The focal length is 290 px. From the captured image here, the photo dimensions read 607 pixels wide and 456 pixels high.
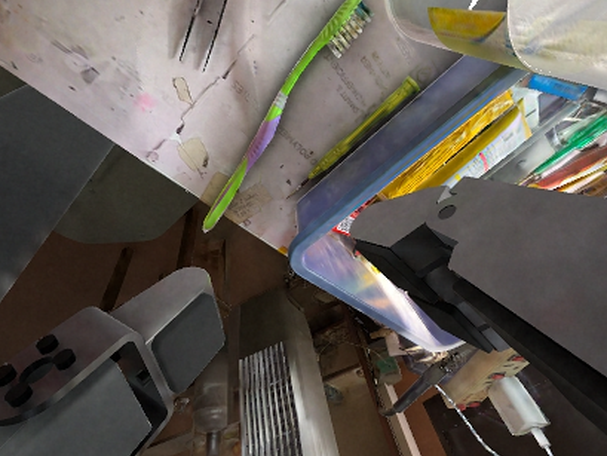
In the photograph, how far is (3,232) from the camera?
0.262 m

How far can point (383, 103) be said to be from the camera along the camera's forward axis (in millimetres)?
203

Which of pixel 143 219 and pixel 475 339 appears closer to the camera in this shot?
pixel 475 339

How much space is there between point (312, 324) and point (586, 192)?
1.675 m

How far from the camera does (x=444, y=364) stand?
0.395 m

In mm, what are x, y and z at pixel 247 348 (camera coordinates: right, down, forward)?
(-287, 565, 1430)

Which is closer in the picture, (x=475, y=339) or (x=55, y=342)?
(x=55, y=342)

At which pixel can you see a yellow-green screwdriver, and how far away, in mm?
(342,146), 215 mm

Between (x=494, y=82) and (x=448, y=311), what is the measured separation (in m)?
0.122

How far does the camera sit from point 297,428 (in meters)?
1.141

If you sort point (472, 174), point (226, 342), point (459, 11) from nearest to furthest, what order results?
point (459, 11), point (472, 174), point (226, 342)

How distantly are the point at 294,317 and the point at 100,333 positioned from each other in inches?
59.37

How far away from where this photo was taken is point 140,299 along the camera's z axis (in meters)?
0.084

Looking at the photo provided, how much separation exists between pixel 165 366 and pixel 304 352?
144.0cm

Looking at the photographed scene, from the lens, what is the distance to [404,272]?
76 mm

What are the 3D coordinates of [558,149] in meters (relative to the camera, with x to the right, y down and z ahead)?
(0.213, -0.069, 0.264)

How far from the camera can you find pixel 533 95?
0.726 feet

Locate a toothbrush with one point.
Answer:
(353,8)

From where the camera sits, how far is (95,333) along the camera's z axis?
0.067 m
